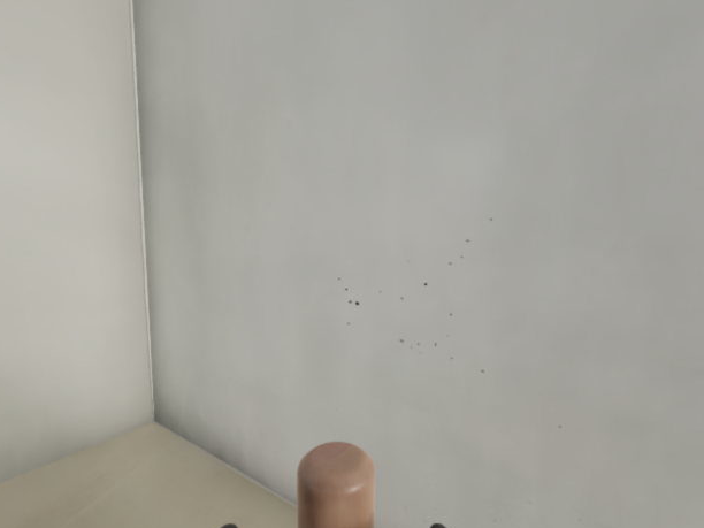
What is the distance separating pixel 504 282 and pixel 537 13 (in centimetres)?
23.3

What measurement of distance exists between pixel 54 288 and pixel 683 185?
0.850 meters

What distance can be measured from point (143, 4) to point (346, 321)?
2.376 feet

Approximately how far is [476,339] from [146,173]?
0.699m

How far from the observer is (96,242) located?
0.671 m

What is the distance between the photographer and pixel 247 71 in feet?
1.729

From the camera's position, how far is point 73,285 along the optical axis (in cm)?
64.3

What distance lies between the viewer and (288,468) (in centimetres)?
52.1

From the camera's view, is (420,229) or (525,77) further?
(420,229)

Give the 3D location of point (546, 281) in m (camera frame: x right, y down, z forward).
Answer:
(0.173, 0.016, 0.311)

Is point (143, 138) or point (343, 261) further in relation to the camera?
point (143, 138)

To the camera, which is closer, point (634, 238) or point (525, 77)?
point (634, 238)

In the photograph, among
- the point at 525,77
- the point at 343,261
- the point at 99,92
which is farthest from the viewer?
the point at 99,92

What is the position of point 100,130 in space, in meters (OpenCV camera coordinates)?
(-0.468, -0.247, 0.674)

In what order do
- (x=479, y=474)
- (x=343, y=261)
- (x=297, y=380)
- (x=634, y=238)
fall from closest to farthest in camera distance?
(x=634, y=238)
(x=479, y=474)
(x=343, y=261)
(x=297, y=380)

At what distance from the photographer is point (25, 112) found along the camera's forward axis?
589mm

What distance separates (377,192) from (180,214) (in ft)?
1.392

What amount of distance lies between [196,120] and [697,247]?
2.180 feet

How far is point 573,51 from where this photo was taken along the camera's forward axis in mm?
294

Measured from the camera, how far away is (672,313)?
0.263 metres

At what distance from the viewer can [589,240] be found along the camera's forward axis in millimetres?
292

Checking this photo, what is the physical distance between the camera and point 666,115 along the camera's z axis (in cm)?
26.2

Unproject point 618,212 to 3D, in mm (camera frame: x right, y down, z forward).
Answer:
(211, -40, 281)
